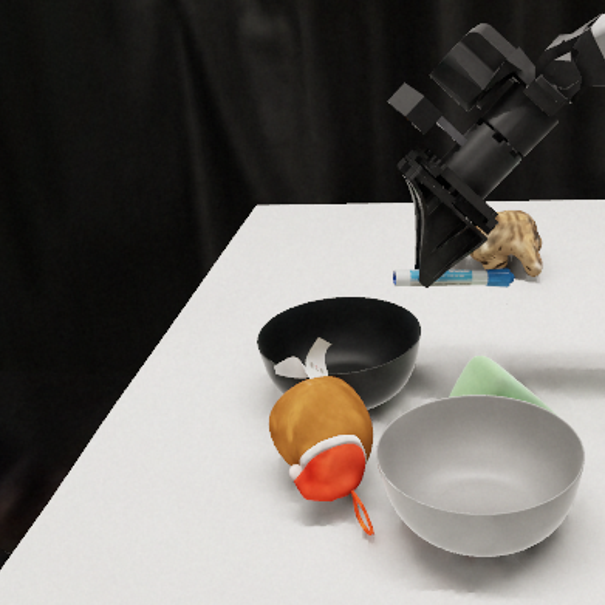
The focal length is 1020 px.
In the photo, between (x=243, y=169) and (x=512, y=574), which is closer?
(x=512, y=574)

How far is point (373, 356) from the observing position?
44.92 inches

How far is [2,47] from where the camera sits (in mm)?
1854

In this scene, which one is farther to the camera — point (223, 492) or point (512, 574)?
point (223, 492)

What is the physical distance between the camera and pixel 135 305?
2.069 meters

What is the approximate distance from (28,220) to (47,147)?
16.9 centimetres

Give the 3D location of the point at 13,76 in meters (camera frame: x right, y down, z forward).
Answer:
(-0.540, -0.421, 1.876)

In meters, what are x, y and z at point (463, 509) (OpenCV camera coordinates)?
(0.139, 0.178, 0.902)

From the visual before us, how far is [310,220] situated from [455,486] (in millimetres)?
702

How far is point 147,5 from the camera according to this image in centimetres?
174.2

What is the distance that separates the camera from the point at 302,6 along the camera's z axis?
5.507ft

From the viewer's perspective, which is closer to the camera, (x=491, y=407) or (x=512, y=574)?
(x=512, y=574)

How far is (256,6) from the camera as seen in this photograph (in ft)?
5.598

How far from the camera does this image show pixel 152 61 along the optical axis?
178.5 cm

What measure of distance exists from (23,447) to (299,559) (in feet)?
3.688

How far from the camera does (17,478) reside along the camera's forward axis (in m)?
1.790

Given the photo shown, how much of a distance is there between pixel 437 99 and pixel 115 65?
586mm
